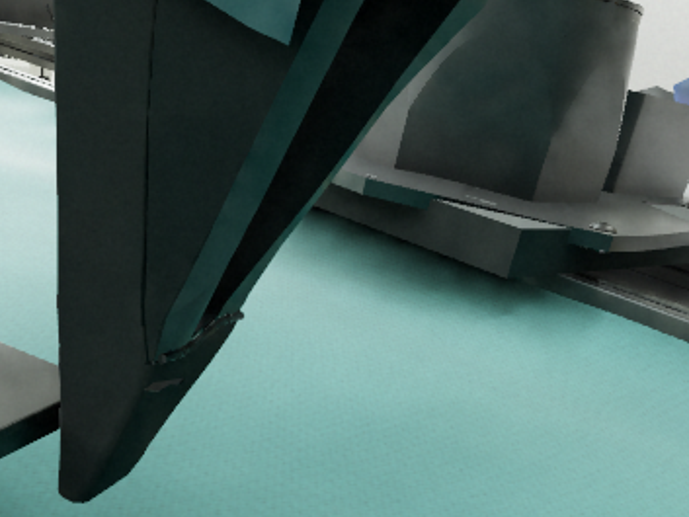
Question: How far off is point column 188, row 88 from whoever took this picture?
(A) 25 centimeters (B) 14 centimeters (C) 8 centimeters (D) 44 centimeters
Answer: C

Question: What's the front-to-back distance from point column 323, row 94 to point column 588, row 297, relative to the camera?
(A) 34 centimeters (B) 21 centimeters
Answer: B

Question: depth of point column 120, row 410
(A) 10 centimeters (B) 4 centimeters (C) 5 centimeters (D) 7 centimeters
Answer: A

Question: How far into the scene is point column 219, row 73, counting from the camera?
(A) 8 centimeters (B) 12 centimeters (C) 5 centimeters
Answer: A

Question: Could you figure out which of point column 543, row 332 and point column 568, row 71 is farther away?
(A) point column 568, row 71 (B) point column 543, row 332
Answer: A

